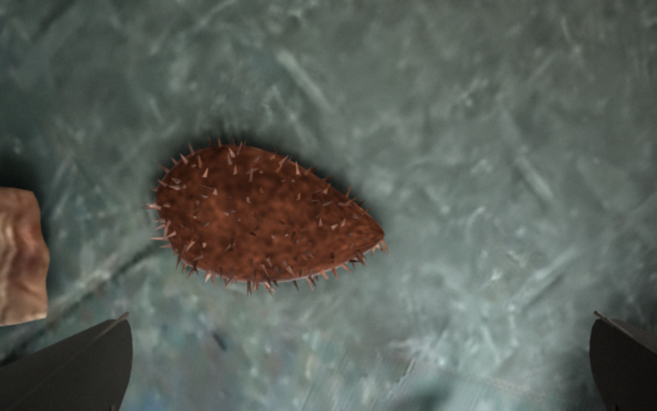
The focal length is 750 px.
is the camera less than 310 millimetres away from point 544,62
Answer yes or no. Yes
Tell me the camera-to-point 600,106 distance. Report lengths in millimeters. 148 millimetres
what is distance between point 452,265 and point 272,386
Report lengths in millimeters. 45 millimetres
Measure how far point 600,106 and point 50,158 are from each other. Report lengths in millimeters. 106 millimetres
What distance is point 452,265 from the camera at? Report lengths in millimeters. 152 millimetres
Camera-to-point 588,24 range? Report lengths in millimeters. 143 millimetres
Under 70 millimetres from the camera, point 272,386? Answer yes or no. No
